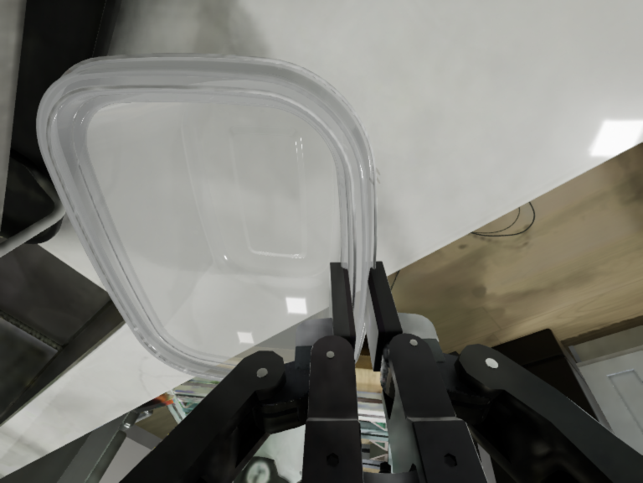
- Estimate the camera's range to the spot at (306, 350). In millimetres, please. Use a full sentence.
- In this image, the depth of the spot at (306, 350) is roughly 98 mm.
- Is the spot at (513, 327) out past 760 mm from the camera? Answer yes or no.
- Yes.
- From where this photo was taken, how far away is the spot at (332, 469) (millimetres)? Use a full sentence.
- From where the picture was taken, the spot at (332, 469) is about 64 mm away.
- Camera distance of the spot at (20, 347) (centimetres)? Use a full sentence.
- The distance from the camera to the spot at (20, 347) is 74.0 cm.
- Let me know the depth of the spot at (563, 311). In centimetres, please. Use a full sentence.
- The spot at (563, 311) has a depth from the camera of 138.3 cm.
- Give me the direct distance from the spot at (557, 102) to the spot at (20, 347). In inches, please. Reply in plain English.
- Straight-line distance, the spot at (557, 102) to the spot at (20, 347): 40.6 in.
